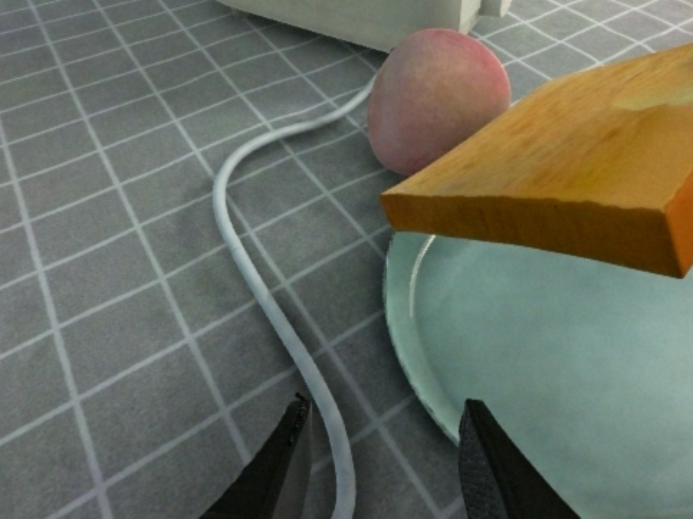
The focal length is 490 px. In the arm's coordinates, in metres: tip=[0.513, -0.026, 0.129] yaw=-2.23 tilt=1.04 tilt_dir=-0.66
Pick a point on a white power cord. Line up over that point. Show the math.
White power cord: at (311, 377)
Going straight down, the gripper lands at: (385, 482)
Offset right in the picture ≈ -0.028 m
Offset up in the picture ≈ 0.031 m
Picture right, in the arm's axes = (cos(yaw), sin(yaw)) = (cos(-2.23), sin(-2.23)) = (-0.612, -0.790)
Picture up, in the arm's axes = (-sin(yaw), cos(yaw)) = (0.790, -0.612)
Move = offset right · picture right + offset up · picture up = -0.028 · (-0.612, -0.790) + 0.031 · (0.790, -0.612) = (0.042, 0.003) m
New position = tip + move = (0.513, -0.026) + (0.042, 0.003) = (0.555, -0.023) m
Length of the move = √(0.042² + 0.003²) = 0.042 m
Lined up already (within 0.02 m)? 0.042 ≥ 0.02, so no
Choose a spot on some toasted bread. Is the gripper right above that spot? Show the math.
Toasted bread: at (670, 138)
Going straight down, the gripper lands at: (385, 482)
Offset right in the picture ≈ 0.069 m
Offset up in the picture ≈ 0.047 m
Picture right, in the arm's axes = (cos(yaw), sin(yaw)) = (cos(-2.23), sin(-2.23)) = (-0.612, -0.790)
Picture up, in the arm's axes = (-sin(yaw), cos(yaw)) = (0.790, -0.612)
Move = offset right · picture right + offset up · picture up = 0.069 · (-0.612, -0.790) + 0.047 · (0.790, -0.612) = (-0.005, -0.083) m
New position = tip + move = (0.513, -0.026) + (-0.005, -0.083) = (0.508, -0.109) m
Length of the move = √((-0.005)² + (-0.083)²) = 0.083 m
Lined up (within 0.02 m)? 0.083 ≥ 0.02, so no
